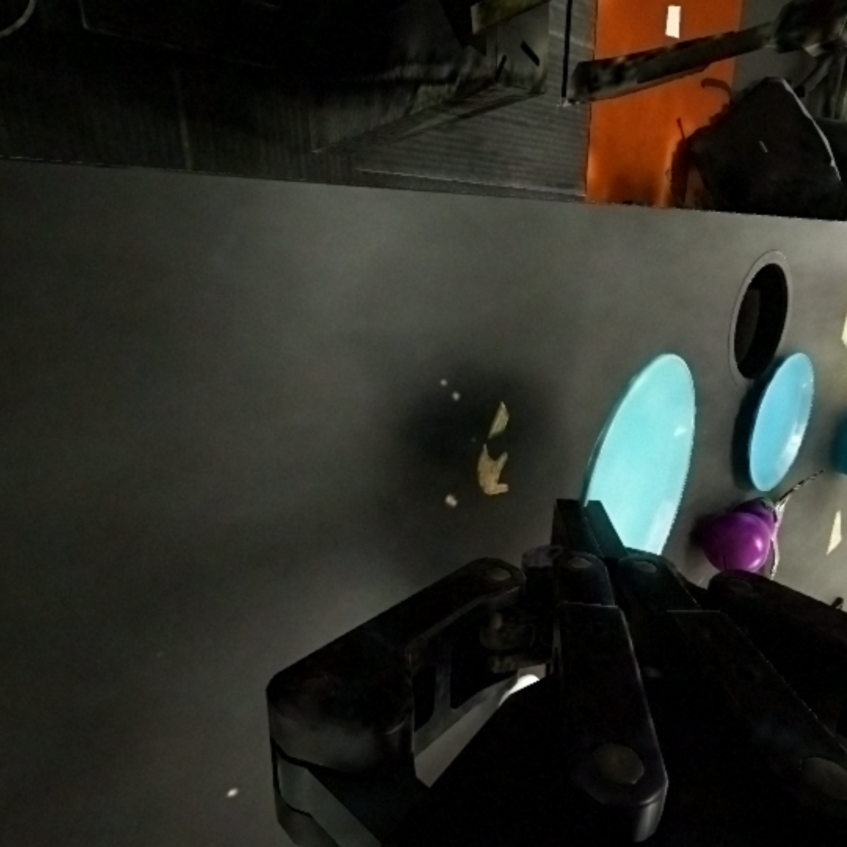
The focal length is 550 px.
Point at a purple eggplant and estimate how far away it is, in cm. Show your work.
Pixel: (736, 535)
Endpoints: (730, 513), (760, 566)
Span in the image = √((760 − 730)² + (566 − 513)²) = 61 px
True span ≈ 3.7 cm
Distance from the camera = focal length × true span ÷ span in the image = 550 × 3.7 ÷ 61 = 33.4 cm
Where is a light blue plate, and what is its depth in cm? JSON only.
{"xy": [628, 461], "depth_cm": 20.0}
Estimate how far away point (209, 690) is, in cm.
17.3
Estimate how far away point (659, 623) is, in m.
0.102
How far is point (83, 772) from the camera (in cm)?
15.4
